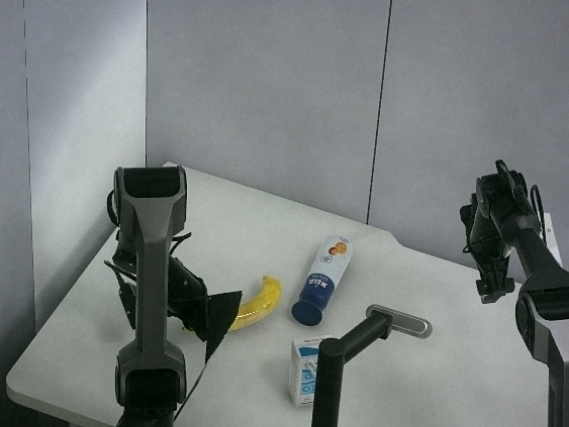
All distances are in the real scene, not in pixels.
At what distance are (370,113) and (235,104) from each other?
23.9cm

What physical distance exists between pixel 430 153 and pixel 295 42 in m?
0.276

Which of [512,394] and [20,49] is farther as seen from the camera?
[512,394]

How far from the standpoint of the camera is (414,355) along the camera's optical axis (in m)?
3.815

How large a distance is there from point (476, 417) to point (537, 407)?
9.8cm

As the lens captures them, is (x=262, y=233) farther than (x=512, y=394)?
Yes

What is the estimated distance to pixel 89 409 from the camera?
12.099 ft

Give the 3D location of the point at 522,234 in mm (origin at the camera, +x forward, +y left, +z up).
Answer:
(3366, -325, -29)

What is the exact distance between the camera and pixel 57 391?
3712 mm

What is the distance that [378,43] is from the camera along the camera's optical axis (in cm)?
379.2

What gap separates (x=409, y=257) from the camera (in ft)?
13.077

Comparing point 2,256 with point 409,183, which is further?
point 409,183

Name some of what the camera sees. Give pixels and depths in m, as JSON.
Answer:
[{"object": "yellow banana", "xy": [258, 311], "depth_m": 3.803}]

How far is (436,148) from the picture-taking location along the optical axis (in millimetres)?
3879

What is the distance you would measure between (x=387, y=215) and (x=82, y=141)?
1.719 feet

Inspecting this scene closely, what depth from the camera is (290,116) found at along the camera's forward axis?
396.0cm

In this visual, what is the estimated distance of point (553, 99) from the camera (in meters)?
3.724

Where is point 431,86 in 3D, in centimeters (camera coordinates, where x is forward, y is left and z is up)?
(380.3, -22.6, 19.7)
